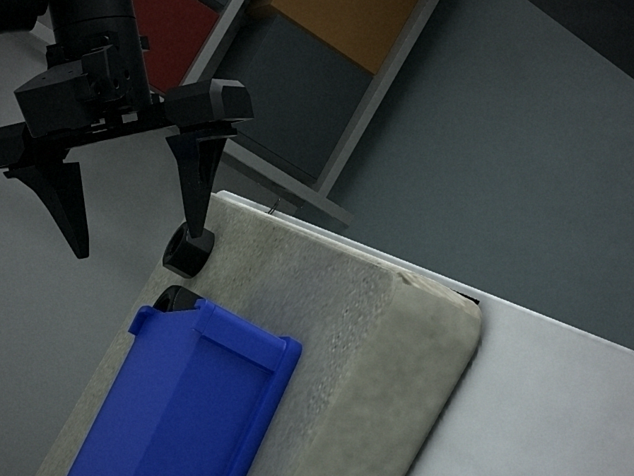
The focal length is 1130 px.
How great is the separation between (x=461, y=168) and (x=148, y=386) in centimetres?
178.7

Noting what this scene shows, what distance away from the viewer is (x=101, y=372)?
1046 mm

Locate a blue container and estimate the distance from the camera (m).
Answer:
[164, 450], 0.633 m

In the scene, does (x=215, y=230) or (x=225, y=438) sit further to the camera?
(x=215, y=230)

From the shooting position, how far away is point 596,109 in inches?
80.73

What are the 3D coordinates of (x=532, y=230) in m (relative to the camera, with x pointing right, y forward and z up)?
(0.389, 2.026, 0.014)

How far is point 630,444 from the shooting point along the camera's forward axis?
1.565 feet

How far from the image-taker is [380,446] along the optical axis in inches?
23.89

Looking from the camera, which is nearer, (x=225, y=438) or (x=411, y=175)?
(x=225, y=438)

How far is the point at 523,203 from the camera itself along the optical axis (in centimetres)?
210.4

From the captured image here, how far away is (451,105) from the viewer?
8.612 ft

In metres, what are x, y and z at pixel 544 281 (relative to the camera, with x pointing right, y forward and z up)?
(0.387, 1.907, -0.073)

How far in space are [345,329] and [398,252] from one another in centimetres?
184.1

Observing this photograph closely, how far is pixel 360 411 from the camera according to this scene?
0.60 metres

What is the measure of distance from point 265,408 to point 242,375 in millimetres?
23

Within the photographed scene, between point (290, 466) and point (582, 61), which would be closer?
point (290, 466)

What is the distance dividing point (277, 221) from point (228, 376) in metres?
0.21

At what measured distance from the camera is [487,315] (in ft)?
2.07
